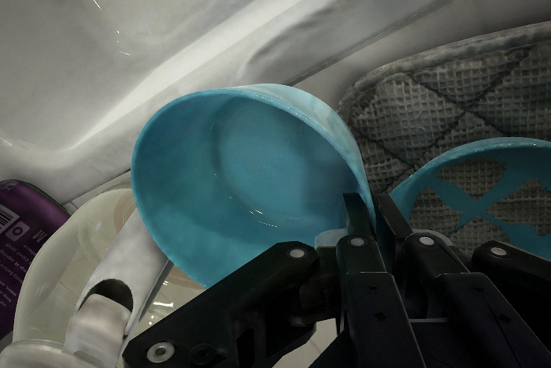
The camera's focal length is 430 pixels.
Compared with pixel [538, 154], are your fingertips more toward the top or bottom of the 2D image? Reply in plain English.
The fingertips are closer to the bottom edge than pixel [538, 154].

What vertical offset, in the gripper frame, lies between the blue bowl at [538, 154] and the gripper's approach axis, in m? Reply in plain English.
About 0.004 metres up.

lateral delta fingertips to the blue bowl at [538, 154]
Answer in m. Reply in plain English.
For the blue bowl at [538, 154]: 0.105 metres right.

